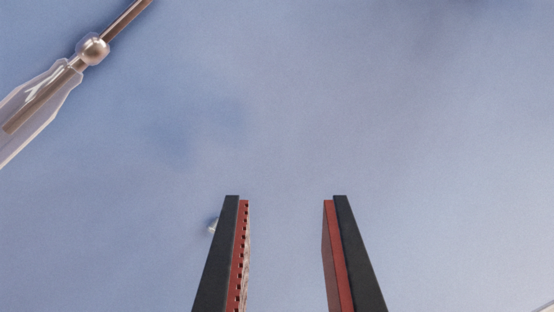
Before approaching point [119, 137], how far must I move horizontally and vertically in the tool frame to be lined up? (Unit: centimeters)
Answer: 5.8 cm to the left; 2.3 cm up
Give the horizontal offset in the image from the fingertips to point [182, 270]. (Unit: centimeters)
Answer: 4.3 cm to the left
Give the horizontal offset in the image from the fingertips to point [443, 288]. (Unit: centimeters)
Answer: 9.5 cm to the right
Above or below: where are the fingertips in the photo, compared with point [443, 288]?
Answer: above
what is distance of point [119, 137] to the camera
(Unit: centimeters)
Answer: about 17.1 cm
